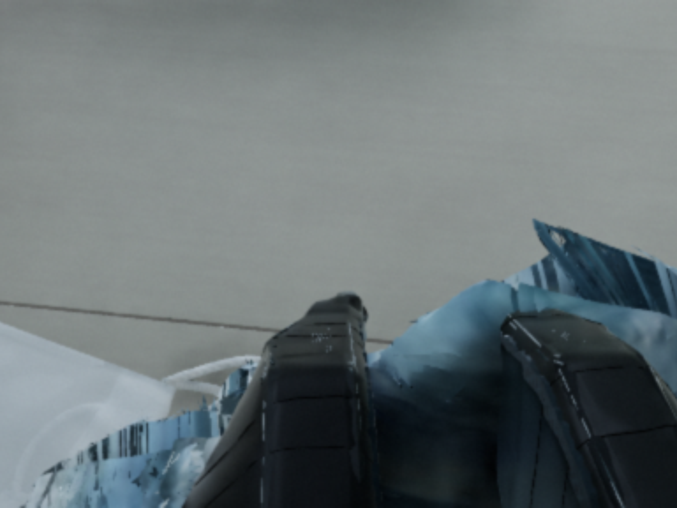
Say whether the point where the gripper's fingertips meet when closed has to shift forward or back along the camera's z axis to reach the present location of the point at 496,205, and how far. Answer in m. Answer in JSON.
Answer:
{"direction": "forward", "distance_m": 0.256}

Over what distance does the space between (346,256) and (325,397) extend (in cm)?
28.3

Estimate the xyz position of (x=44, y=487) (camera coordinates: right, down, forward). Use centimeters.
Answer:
(-5.1, 4.0, 16.8)

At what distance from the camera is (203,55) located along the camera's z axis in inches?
16.30

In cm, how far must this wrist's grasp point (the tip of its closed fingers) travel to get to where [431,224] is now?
25.5

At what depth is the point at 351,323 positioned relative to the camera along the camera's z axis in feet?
0.309

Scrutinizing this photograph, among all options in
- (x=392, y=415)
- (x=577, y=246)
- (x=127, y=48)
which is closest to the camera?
(x=392, y=415)

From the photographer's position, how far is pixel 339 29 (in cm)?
41.8

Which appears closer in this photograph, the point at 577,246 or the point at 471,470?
the point at 471,470

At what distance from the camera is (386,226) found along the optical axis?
0.362 metres

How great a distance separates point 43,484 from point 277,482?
117mm

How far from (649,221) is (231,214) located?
154 millimetres

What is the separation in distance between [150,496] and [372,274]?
0.687ft

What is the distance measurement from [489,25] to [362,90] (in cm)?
6.4

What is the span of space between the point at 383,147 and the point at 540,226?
0.882 ft

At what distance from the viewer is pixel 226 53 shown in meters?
0.414

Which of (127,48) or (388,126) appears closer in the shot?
(388,126)

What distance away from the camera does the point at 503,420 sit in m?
0.091

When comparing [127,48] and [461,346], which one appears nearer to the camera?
[461,346]

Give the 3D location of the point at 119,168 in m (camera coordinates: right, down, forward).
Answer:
(-0.086, -0.034, 0.384)

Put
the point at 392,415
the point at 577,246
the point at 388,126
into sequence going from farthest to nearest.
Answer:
the point at 388,126, the point at 577,246, the point at 392,415

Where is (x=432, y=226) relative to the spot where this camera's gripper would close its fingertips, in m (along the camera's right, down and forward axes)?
(0.026, -0.017, 0.253)

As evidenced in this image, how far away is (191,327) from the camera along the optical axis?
34.3 centimetres

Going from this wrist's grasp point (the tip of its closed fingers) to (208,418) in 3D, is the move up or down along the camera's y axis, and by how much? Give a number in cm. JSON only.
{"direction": "down", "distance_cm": 2.1}

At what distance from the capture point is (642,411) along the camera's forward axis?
0.070 meters

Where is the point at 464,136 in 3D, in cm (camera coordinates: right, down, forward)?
(4.9, -4.6, 38.3)

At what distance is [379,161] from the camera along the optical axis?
0.378m
